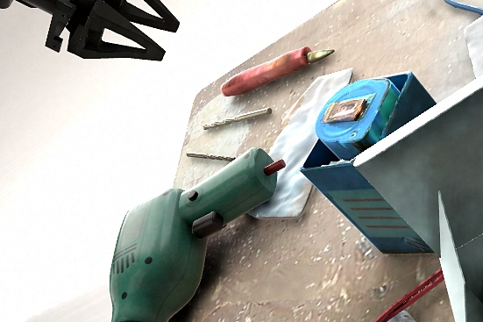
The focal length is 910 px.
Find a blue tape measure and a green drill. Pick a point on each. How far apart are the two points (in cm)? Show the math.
Blue tape measure: pixel (340, 116), depth ≈ 56.0 cm
Green drill: pixel (173, 249), depth ≈ 71.8 cm
Offset across the image ≈ 15.9 cm
Depth offset = 71.8 − 56.0 = 15.8 cm
Total distance = √(offset across the image² + depth offset²) = √(15.9² + 15.8²) = 22.4 cm
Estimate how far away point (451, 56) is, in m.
0.728
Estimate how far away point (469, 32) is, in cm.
71.2
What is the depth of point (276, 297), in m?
0.672
